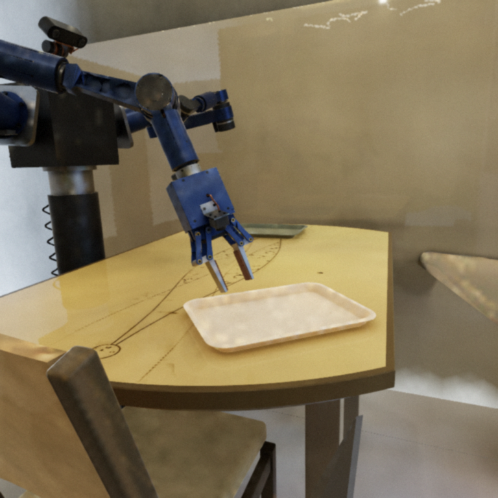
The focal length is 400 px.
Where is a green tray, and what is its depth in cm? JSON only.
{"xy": [257, 230], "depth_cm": 164.4}
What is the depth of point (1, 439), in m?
0.495
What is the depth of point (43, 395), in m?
0.375
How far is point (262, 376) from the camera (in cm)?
54.0
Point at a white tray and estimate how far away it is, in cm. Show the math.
Position in the image: (291, 321)
Edge pixels: (196, 327), (359, 303)
Size in pixels = sqrt((359 - 196)**2 + (327 - 303)**2) = 165 px
Physical size ~ 30.4 cm
Depth = focal length * physical size / size in pixels = 400 * 30.4 / 165 = 73.7 cm
